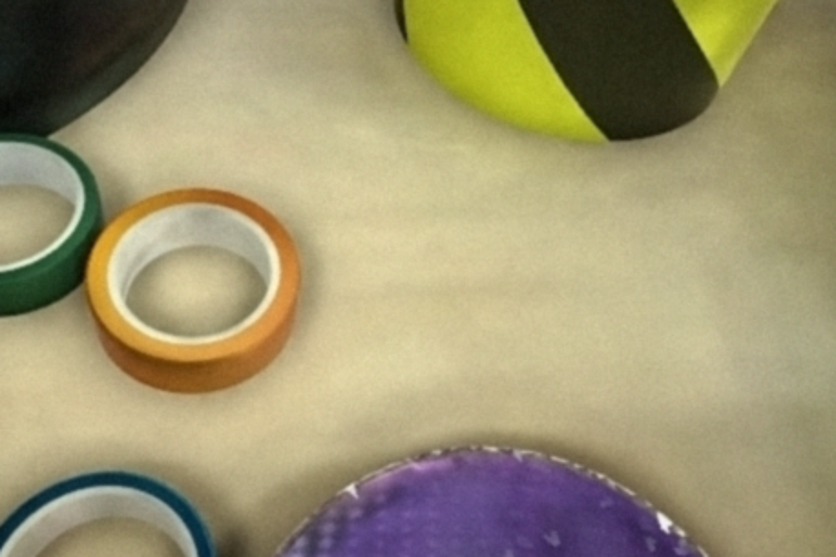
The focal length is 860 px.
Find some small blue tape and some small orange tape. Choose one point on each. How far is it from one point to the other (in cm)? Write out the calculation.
Small blue tape: pixel (4, 548), depth ~ 11.5 cm
Small orange tape: pixel (263, 344), depth ~ 13.9 cm
Difference across the image ~ 3.9 cm
Depth difference = 13.9 - 11.5 = 2.4 cm
Total distance = sqrt(difference across the image**2 + depth difference**2) = sqrt(3.9**2 + 2.4**2) = 4.6 cm
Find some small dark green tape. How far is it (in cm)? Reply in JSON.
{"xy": [10, 165], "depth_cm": 15.6}
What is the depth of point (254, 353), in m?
0.139
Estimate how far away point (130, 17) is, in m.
0.170
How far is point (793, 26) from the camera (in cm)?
22.8
